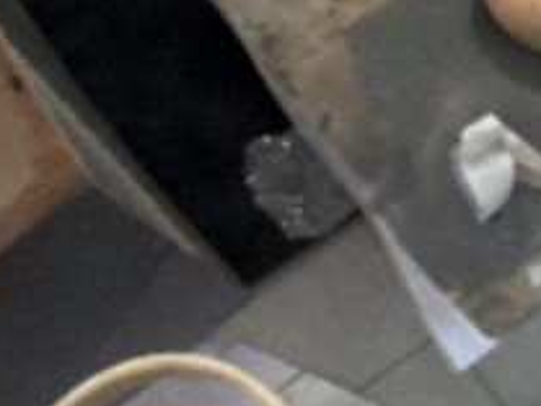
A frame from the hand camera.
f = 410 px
closest between the crumpled clear film seen at <301, 192> and the white scrap seen at <482, 148>: The white scrap.
lens-to-point <203, 153> distance: 65.7 cm.
point <146, 14> depth (from camera): 77.8 cm.
point <104, 91> depth from viewpoint: 74.7 cm.
true distance the white scrap seen at <482, 148> to the crumpled clear film seen at <301, 192>: 7.6 cm.
distance from camera to point <216, 171>: 64.0 cm.
